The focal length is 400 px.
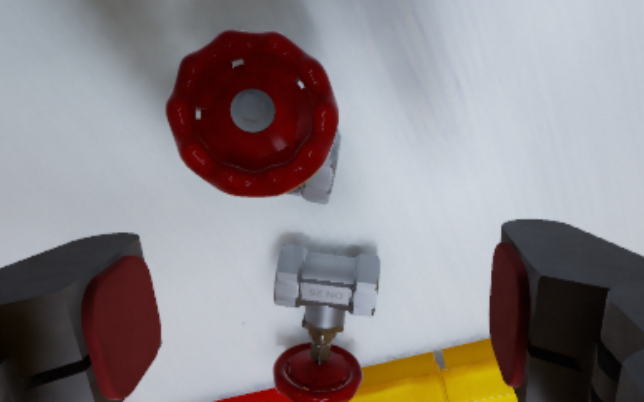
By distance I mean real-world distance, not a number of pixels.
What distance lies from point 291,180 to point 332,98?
34mm

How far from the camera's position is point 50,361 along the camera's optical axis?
8.4 centimetres

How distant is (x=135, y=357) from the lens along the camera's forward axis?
0.103 meters

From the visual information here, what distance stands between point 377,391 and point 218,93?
0.227 meters

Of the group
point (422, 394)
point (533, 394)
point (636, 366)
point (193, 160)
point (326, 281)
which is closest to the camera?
point (636, 366)

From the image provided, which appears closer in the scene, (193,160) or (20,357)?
(20,357)

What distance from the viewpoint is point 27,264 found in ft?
0.333

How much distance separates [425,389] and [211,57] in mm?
241

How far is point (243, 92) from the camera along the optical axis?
15.6 centimetres

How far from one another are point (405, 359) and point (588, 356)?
0.246 metres

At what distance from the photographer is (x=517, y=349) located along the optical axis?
3.11 inches

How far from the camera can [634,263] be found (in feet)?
0.244

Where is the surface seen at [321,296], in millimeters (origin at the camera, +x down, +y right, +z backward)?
(59, 1, -239)

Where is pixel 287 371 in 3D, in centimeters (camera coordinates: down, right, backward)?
(11.7, -2.1, -26.6)

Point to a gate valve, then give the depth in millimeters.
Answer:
[241, 105], 152 millimeters

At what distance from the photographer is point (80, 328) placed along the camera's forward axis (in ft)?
0.287

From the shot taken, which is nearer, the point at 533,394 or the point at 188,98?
the point at 533,394

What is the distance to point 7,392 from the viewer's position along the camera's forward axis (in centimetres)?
7.9
